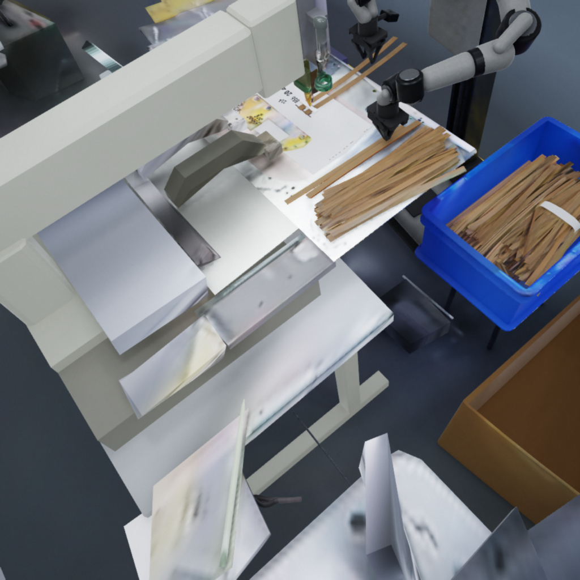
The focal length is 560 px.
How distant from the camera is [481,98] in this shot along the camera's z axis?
2.03 metres

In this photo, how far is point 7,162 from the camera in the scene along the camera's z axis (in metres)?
1.15

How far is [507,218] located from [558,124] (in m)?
0.37

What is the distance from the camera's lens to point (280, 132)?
164.9 centimetres

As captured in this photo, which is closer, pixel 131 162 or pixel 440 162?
pixel 131 162

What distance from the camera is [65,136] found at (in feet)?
3.83

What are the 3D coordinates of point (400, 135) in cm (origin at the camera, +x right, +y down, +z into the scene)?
(31.1, -43.6, 157.0)

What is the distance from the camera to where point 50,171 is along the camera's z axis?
1.19m

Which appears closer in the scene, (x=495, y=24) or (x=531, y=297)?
(x=531, y=297)

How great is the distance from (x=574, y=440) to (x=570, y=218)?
32.32 inches

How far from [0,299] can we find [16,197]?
27.3 centimetres

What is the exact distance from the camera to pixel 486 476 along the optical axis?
1.91m

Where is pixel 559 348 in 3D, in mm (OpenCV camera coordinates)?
(1048, 228, 2160)

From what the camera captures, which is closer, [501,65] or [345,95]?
[501,65]

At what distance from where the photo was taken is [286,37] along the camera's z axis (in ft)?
4.48

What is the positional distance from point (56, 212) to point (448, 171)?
0.99 m

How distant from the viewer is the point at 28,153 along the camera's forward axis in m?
1.16
